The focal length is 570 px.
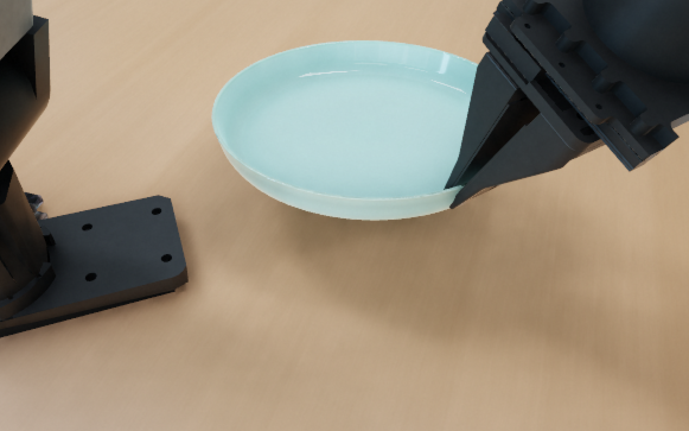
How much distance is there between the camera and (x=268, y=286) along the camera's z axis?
0.315 metres

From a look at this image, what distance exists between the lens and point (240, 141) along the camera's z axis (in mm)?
335

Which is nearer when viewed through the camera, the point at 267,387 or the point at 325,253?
the point at 267,387

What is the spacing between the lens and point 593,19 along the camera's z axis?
0.210 m

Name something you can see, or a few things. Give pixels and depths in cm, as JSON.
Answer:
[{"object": "turquoise dish", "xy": [361, 150], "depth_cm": 32.9}]

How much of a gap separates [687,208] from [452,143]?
6.48 inches

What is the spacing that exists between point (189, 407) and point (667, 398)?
224 mm

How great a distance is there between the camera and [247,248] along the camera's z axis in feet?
1.100

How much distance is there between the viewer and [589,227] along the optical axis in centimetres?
35.8

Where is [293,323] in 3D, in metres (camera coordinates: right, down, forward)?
(-0.027, 0.057, 0.298)

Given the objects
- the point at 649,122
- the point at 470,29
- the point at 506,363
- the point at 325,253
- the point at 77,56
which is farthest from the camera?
the point at 470,29

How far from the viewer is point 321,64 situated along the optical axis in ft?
1.318

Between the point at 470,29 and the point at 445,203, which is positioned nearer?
the point at 445,203

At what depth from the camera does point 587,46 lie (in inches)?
8.13

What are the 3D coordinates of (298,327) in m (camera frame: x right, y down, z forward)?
(-0.024, 0.058, 0.296)

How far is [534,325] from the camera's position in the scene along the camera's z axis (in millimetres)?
303

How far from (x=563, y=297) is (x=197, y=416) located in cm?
20.2

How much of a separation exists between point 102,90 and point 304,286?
0.269 meters
